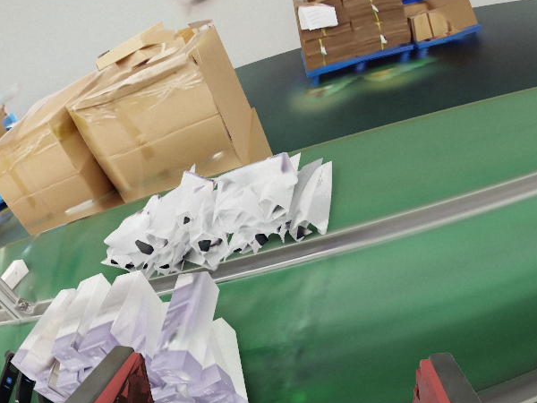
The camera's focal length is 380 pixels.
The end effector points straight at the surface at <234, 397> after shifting 9.8 cm to the left and 28.4 cm down.
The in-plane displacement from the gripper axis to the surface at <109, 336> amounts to 25.2 cm to the left and 19.2 cm down.
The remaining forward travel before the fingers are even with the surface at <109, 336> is 31.1 cm.
